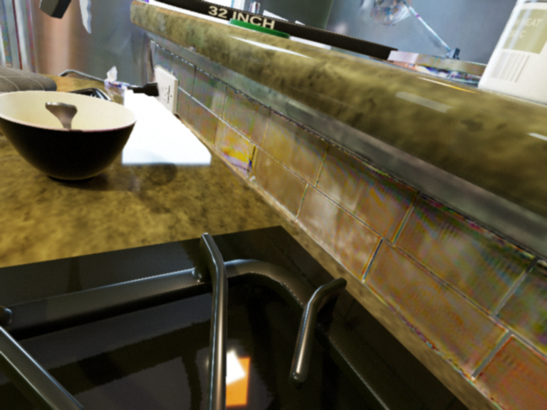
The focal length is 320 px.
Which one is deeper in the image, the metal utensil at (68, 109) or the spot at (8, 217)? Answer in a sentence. As for the spot at (8, 217) and the metal utensil at (68, 109), the farther away is the spot at (8, 217).
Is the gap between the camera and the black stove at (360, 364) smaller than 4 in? No
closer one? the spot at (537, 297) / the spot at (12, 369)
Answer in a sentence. Weighing the spot at (537, 297) against the spot at (12, 369) for camera distance, the nearer is the spot at (12, 369).
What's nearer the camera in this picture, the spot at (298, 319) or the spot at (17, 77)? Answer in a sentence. Checking the spot at (298, 319) against the spot at (17, 77), the one with less depth is the spot at (298, 319).
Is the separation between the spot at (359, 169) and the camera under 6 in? No
